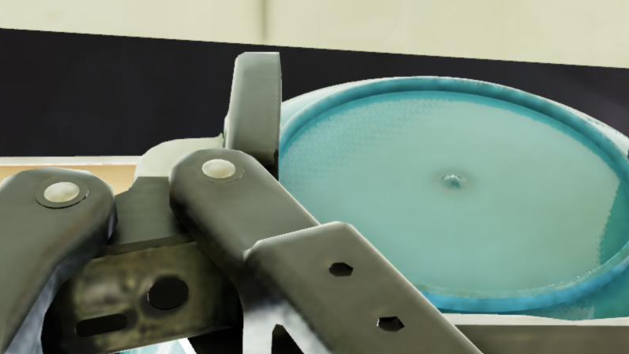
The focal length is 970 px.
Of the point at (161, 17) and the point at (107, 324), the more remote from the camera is the point at (161, 17).
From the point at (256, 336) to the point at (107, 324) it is 0.024 meters.
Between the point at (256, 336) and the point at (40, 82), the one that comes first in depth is the point at (256, 336).
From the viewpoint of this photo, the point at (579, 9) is 0.453 meters away.
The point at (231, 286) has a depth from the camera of 0.122 meters.
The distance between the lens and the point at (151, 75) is 0.265 meters.
